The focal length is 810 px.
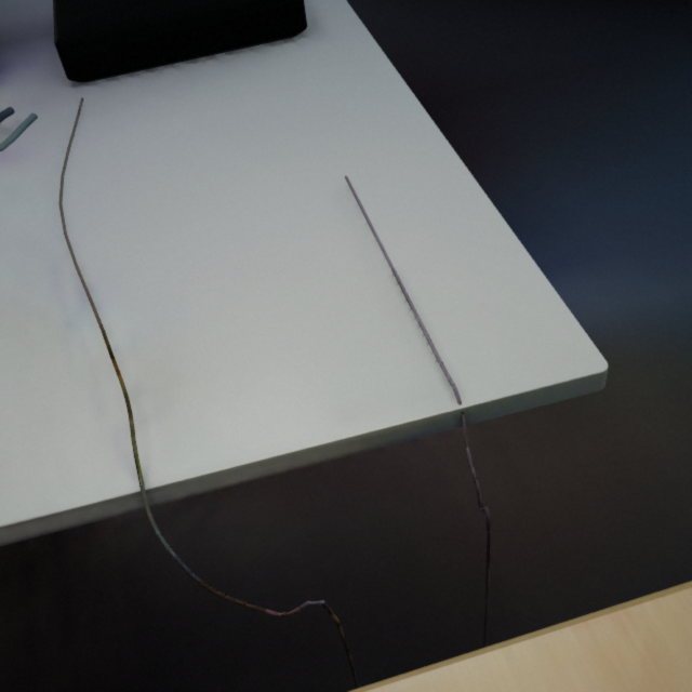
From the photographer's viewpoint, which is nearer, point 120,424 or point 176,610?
point 120,424

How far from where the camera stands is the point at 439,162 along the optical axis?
1.108 metres

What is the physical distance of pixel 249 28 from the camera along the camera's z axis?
138.5 centimetres

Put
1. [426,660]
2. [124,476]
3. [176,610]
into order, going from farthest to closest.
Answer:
[176,610] → [426,660] → [124,476]

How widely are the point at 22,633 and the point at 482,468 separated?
935mm

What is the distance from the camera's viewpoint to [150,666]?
143.6cm

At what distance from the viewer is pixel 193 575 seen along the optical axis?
78.1 centimetres

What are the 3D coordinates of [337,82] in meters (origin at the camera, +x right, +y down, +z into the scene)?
(-0.013, -0.419, 1.298)

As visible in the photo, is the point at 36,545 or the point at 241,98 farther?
the point at 36,545

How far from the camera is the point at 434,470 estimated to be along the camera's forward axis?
1.670 meters

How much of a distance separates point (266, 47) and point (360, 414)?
0.859 meters

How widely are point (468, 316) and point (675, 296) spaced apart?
49.41 inches

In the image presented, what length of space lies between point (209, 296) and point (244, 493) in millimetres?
807

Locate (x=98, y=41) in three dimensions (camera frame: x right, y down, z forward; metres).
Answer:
(-0.404, -0.498, 1.333)

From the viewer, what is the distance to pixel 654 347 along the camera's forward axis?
1.848 m

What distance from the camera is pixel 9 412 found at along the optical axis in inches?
33.78

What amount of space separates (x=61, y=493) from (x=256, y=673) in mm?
772

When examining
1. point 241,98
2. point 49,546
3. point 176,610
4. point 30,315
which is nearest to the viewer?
point 30,315

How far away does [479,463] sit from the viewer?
5.486 ft

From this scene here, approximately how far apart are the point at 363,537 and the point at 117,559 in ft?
1.593

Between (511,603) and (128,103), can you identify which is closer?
(128,103)

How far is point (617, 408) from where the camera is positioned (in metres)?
1.737

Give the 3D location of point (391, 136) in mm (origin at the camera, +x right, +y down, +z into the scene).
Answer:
(66, -300, 1167)
